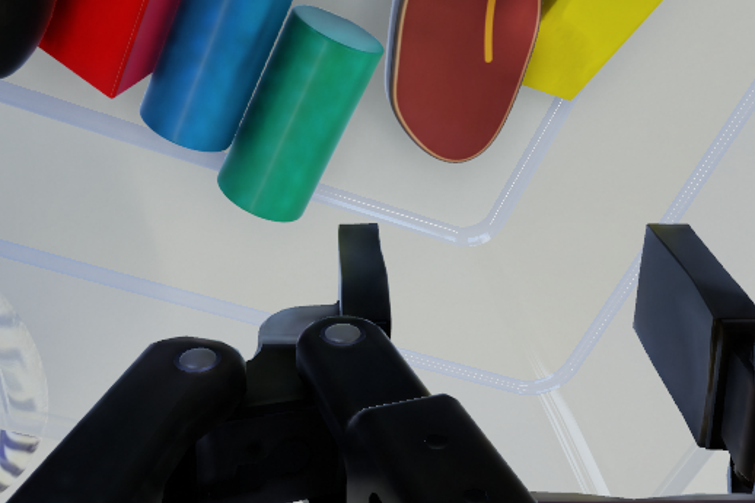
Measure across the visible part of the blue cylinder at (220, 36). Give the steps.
Actual size ≈ 2.9 cm
Edge pixels: (172, 17), (269, 56)
Apparent size = √((269 − 172)² + (56 − 17)²) = 105 px
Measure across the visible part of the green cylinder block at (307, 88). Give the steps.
Actual size ≈ 6.4 cm
Edge pixels: (247, 211), (343, 18)
Apparent size = √((343 − 247)² + (211 − 18)²) = 216 px
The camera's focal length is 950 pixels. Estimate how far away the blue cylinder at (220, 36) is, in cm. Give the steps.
Depth = focal length × actual size / apparent size = 950 × 2.9 / 105 = 26.2 cm
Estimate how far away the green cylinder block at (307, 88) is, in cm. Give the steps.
Depth = focal length × actual size / apparent size = 950 × 6.4 / 216 = 28.1 cm
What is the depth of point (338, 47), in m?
0.262
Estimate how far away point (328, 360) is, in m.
0.118
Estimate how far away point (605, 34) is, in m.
0.287
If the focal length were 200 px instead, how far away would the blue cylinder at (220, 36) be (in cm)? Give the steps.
Depth = focal length × actual size / apparent size = 200 × 2.9 / 105 = 5.5 cm
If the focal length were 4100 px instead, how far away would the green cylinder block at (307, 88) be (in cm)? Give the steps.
Depth = focal length × actual size / apparent size = 4100 × 6.4 / 216 = 121.5 cm
